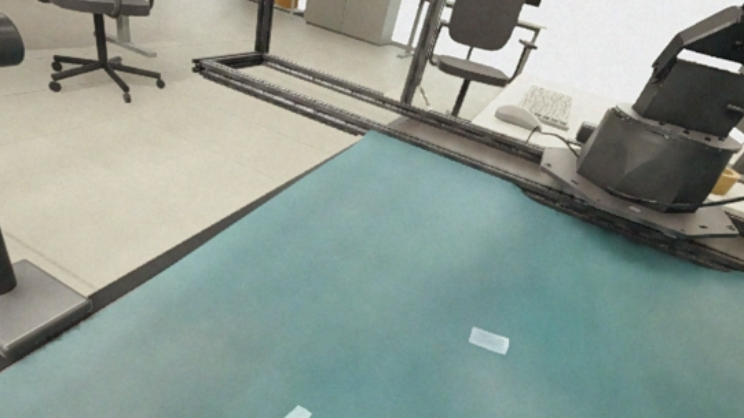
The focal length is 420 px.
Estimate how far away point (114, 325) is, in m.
0.239
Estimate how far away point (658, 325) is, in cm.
35.1
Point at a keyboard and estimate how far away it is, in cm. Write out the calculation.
Location: (548, 113)
Opposite edges: (521, 98), (570, 114)
Size in the image = √((570 - 521)² + (114 - 98)²) = 52 px
True size ≈ 11.9 cm
Distance from the camera = focal length · true size / size in the image = 420 · 11.9 / 52 = 96.1 cm
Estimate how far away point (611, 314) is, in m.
0.350
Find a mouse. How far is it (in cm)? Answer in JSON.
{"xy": [509, 117], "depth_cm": 85.0}
